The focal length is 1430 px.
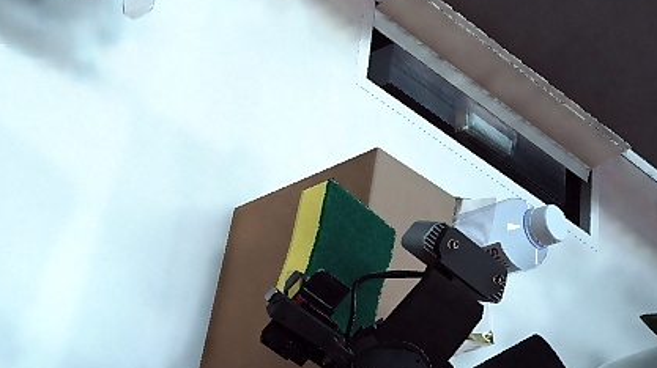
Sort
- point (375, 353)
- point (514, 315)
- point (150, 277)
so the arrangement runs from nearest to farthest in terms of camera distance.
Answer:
point (375, 353) < point (150, 277) < point (514, 315)

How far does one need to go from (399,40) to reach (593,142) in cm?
28.8

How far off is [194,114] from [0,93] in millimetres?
197

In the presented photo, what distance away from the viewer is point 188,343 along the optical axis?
1.130 m

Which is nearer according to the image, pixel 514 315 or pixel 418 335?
pixel 418 335

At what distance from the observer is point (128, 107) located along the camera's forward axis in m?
1.153

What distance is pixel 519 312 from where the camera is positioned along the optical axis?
1469mm

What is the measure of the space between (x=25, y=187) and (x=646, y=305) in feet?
2.787

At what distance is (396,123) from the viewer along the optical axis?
4.621 ft

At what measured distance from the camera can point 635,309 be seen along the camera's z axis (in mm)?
1634

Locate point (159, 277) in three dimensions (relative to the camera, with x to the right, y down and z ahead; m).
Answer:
(-0.133, 0.074, 1.127)

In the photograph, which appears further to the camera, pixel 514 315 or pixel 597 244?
pixel 597 244

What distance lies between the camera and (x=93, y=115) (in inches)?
44.21

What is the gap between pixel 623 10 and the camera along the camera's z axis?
1.464 metres

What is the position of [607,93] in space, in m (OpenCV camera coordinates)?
(0.307, -0.100, 1.593)

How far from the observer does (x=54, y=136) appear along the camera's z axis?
1.088 m

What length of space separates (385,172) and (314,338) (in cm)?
26.3
